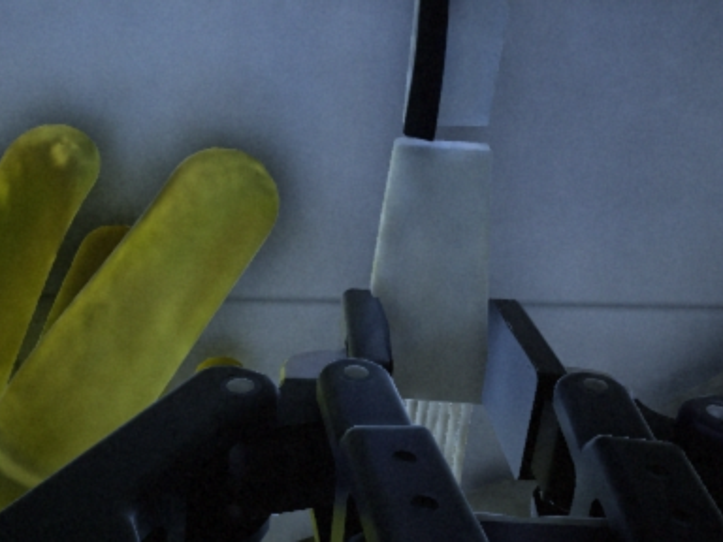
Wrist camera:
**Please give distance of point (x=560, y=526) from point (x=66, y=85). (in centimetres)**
I get 15.0 cm.

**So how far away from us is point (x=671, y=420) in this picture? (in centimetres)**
About 13.1 cm.

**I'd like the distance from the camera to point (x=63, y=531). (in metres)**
0.083 m or so.

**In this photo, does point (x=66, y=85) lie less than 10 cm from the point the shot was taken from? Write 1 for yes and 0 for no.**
0

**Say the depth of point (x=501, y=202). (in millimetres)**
I'd say 201 mm.

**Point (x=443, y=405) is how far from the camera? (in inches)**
Approximately 6.8 in.

